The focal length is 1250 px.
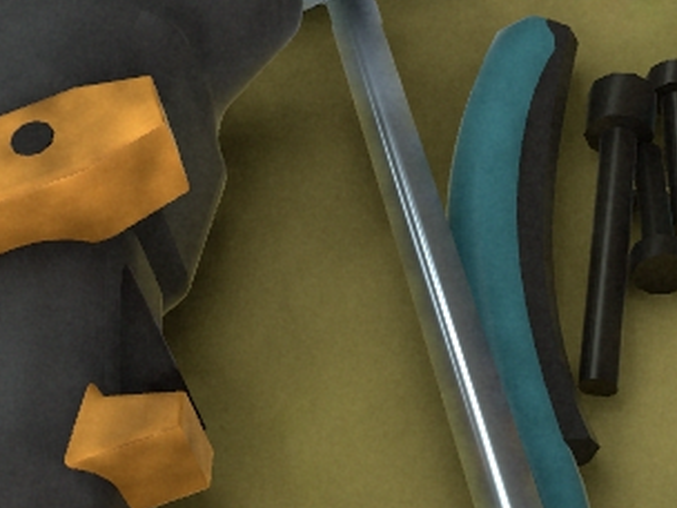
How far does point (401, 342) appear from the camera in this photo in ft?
0.64

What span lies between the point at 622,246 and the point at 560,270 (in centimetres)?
1.1

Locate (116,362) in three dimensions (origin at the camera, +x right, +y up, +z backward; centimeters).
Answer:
(-2.7, -1.3, -14.9)

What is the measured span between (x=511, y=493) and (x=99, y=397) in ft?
0.17

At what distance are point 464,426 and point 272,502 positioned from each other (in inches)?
1.36

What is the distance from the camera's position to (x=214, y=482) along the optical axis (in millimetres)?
186

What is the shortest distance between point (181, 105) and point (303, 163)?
0.04 meters

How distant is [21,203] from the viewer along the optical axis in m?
0.15

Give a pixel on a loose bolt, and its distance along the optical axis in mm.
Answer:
[604,130], 207 mm

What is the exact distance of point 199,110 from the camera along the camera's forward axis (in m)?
0.19

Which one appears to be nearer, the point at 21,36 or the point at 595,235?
the point at 21,36

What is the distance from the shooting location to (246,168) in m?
0.22

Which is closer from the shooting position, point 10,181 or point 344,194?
point 10,181

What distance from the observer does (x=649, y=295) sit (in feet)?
0.64

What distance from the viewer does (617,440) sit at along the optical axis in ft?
0.59

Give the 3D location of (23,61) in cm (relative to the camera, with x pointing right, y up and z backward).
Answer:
(-4.1, 2.5, -16.4)

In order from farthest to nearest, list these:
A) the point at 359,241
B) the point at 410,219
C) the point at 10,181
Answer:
1. the point at 359,241
2. the point at 410,219
3. the point at 10,181

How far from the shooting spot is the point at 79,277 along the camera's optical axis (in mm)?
152
